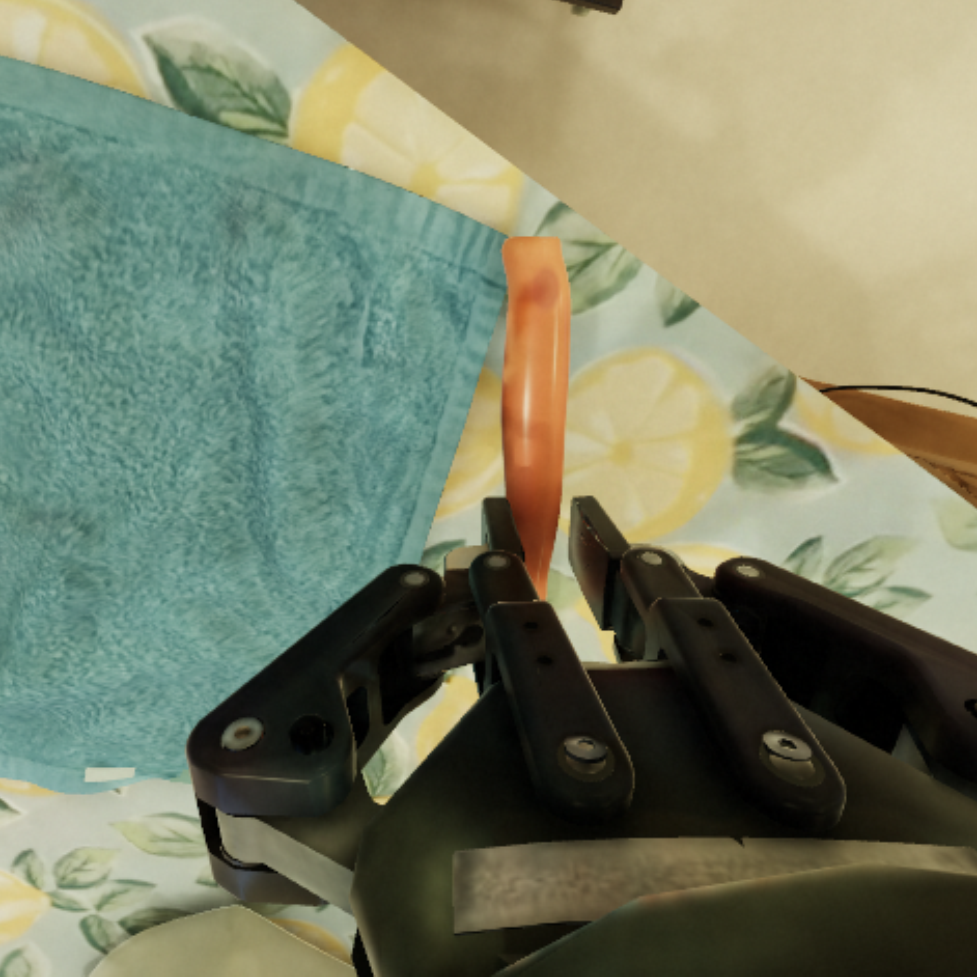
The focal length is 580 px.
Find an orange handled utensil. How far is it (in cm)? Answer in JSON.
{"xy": [534, 388], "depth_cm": 15.0}
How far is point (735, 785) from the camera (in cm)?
7.3
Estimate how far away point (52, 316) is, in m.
0.193
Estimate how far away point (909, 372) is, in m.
0.990
